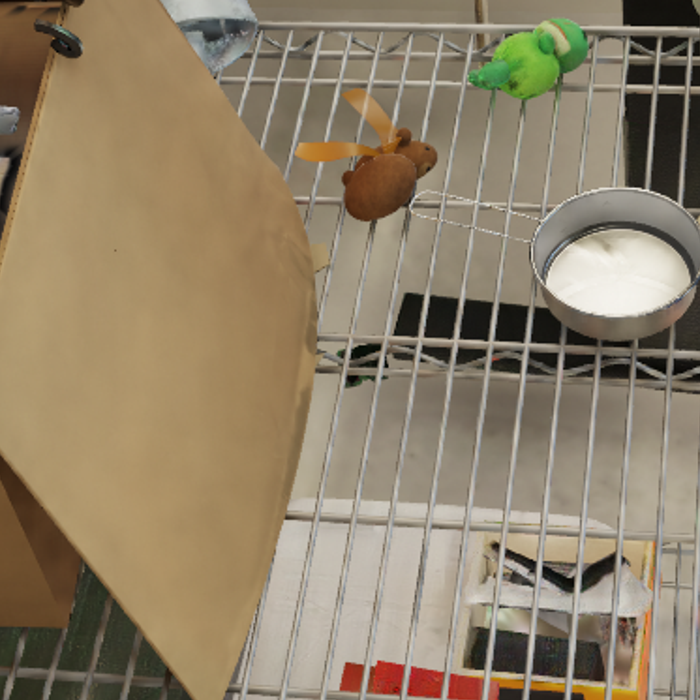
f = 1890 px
What's the distance from my viewpoint to the brown cardboard box @ (115, 207)? (in cm)
96.2
What's the depth to the spot at pixel (70, 303)? (in cm)
90.0
Tell me how far it is between the silver pot @ (608, 263) and the plush elk @ (378, 182). (in cm)
14.4
What's the length of the vector from the brown cardboard box @ (115, 207) to the spot at pixel (70, 303)? (in cm)
8.1
Can you tell if the plush elk @ (378, 182) is closer to the camera than the spot at pixel (404, 554)? Write 1 for yes and 0 for no.
1
